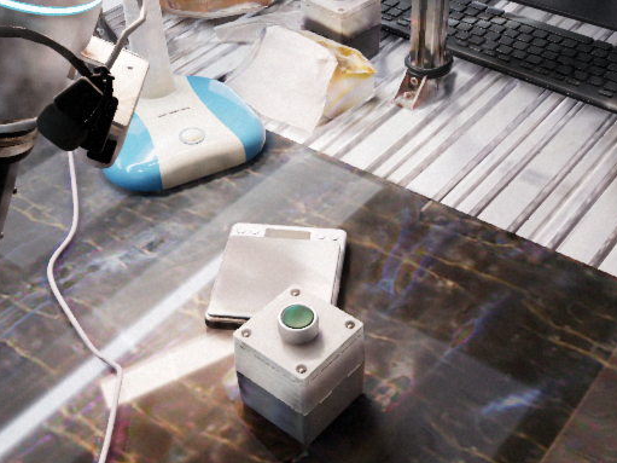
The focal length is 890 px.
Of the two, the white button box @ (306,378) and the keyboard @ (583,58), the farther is the keyboard.
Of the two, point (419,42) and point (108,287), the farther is point (419,42).
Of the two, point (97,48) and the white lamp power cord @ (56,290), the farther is the white lamp power cord @ (56,290).
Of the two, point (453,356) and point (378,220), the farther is point (378,220).
